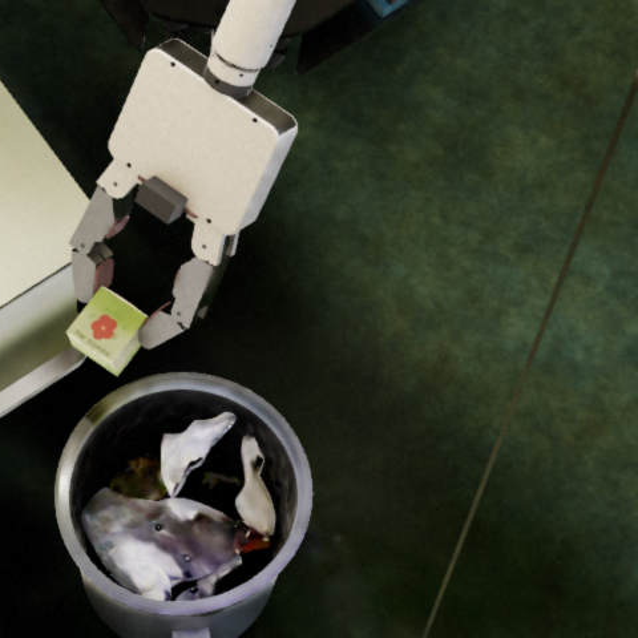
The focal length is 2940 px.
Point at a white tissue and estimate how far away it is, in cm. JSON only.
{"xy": [197, 440], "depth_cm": 312.8}
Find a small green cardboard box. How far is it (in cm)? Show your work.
Pixel: (114, 335)
Opposite edges: (89, 357), (130, 303)
Size in the image = sqrt((130 - 89)^2 + (357 - 303)^2) = 68 px
Actual size ≈ 6.8 cm
Depth = focal length * actual size / size in the image = 2940 * 6.8 / 68 = 294.0 cm
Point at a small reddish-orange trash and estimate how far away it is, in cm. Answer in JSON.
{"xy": [250, 541], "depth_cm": 317.6}
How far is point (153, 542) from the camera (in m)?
3.138
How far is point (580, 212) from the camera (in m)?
3.469
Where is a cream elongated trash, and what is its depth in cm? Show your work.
Pixel: (253, 461)
Opposite edges: (241, 441), (260, 532)
Size in the image = sqrt((260 - 241)^2 + (532 - 441)^2) = 93 px
Actual size ≈ 10.4 cm
Depth = focal length * actual size / size in the image = 2940 * 10.4 / 93 = 328.8 cm
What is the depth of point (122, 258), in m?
3.447
